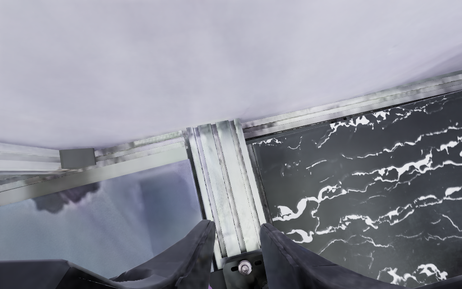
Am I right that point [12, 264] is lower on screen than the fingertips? Yes.
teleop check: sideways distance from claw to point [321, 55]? 3.3 in to the right, approximately.
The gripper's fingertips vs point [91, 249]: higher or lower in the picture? The gripper's fingertips are higher in the picture.
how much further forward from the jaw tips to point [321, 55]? Looks like 5.5 in.
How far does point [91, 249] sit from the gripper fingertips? Approximately 12.3 in.
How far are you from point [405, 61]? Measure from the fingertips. Distance is 12.7 in.
